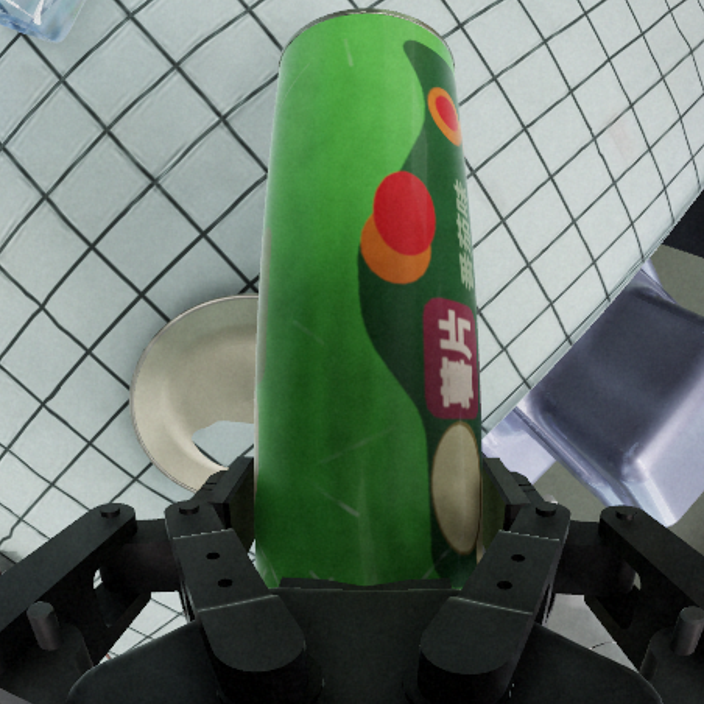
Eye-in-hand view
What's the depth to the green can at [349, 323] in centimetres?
11.5 centimetres.
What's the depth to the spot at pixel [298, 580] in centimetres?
8.4 centimetres.
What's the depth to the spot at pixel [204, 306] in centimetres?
24.5 centimetres.
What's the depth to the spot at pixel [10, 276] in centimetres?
21.7 centimetres.
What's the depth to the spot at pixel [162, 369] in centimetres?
25.9 centimetres.
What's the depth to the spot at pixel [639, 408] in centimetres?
43.8 centimetres.
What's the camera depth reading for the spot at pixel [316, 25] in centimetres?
13.7 centimetres.
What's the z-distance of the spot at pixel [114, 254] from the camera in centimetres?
23.1 centimetres.
